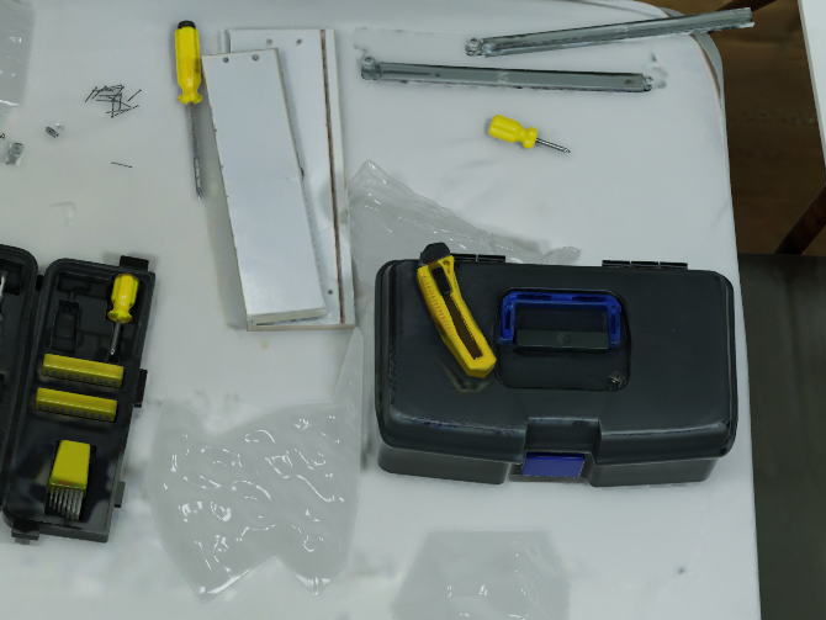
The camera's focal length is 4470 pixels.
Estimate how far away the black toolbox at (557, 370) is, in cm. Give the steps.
Actual size ≈ 36.3 cm
Edges: (374, 366), (737, 375)
Size in the image = √((737 − 374)² + (375 − 366)²) = 363 px
Depth = focal length × actual size / size in the image = 4470 × 36.3 / 363 = 447.0 cm
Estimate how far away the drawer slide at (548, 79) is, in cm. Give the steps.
Actual size ≈ 31.0 cm
Edges: (361, 67), (651, 86)
Size in the image = √((651 − 361)² + (86 − 67)²) = 291 px
Depth = focal length × actual size / size in the image = 4470 × 31.0 / 291 = 476.2 cm
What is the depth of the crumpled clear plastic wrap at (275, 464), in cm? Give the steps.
Actual size ≈ 21.1 cm
Edges: (149, 461), (359, 466)
Size in the image = √((359 − 149)² + (466 − 461)²) = 210 px
Depth = focal length × actual size / size in the image = 4470 × 21.1 / 210 = 449.1 cm
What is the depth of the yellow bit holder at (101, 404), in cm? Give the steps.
Actual size ≈ 8.1 cm
Edges: (35, 398), (115, 411)
Size in the image = √((115 − 35)² + (411 − 398)²) = 81 px
Depth = focal length × actual size / size in the image = 4470 × 8.1 / 81 = 447.0 cm
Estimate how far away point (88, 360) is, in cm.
450.1
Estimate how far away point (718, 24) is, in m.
4.809
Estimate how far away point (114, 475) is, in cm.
446.3
